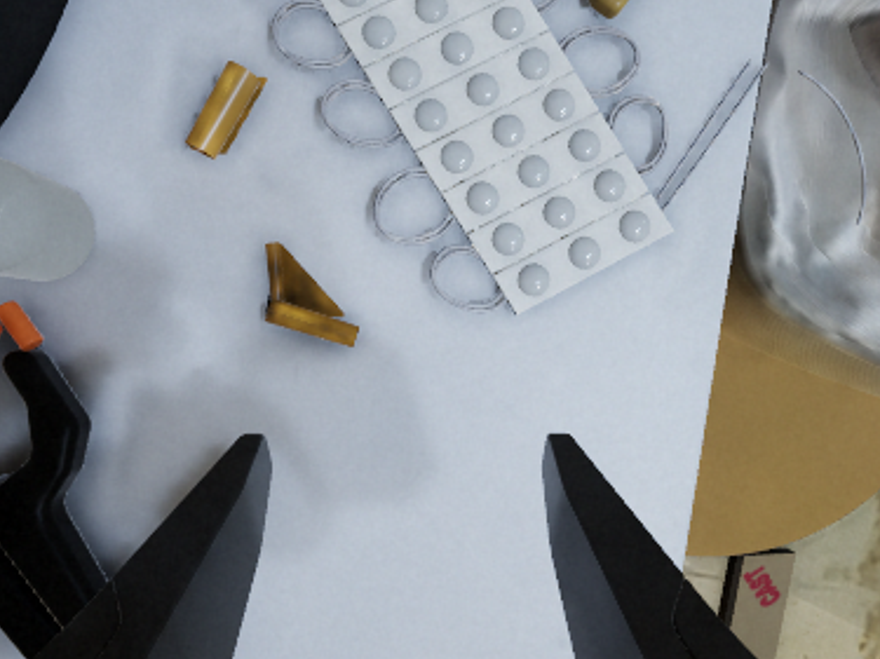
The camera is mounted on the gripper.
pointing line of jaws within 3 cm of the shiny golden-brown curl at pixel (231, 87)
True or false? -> false
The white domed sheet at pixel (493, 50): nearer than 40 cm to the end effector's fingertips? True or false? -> true
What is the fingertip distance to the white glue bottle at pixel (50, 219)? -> 17.5 cm
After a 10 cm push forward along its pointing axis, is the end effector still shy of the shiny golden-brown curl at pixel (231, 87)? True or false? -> true
